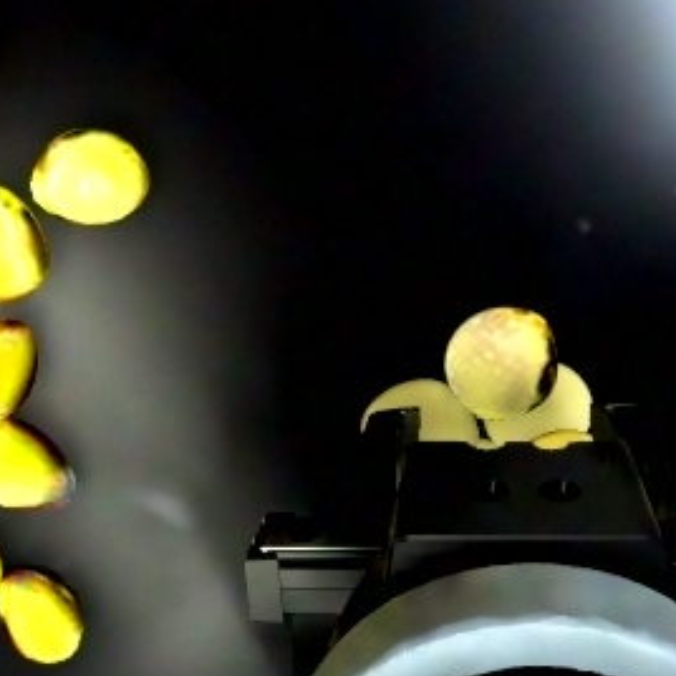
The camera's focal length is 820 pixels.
Is it the case that the surface at (359, 556) lies farther from the camera than the surface at (155, 346)? Answer yes or no.
No.

What margin of depth does the surface at (392, 81) have over the surface at (430, 563)?
~0.106 m.

What's the z-distance of the surface at (175, 525) from the camera?
~0.272 m.

I want to know how far the surface at (452, 208) is from the camera.
~0.224 m.

What depth does the camera see the surface at (530, 21) at?
~0.203 m.

dist the surface at (359, 556) to the surface at (530, 21)?
~0.146 m.

Between the surface at (430, 563) and the surface at (175, 525), what's the distance?
~0.178 m.

